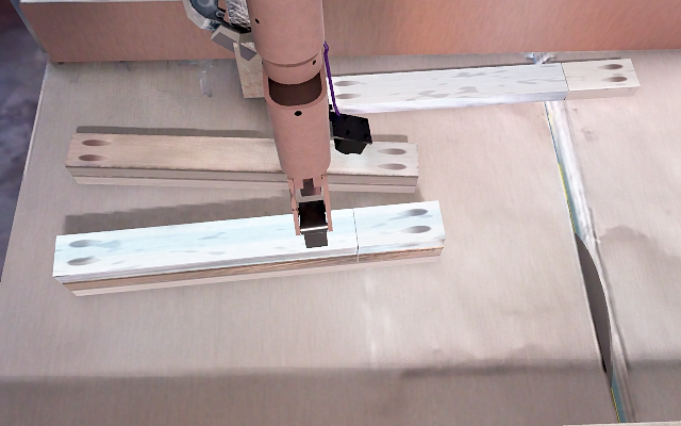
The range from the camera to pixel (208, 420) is 24 inches.
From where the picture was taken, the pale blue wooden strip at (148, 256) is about 24 inches away.
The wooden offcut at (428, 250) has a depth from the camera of 25 inches.
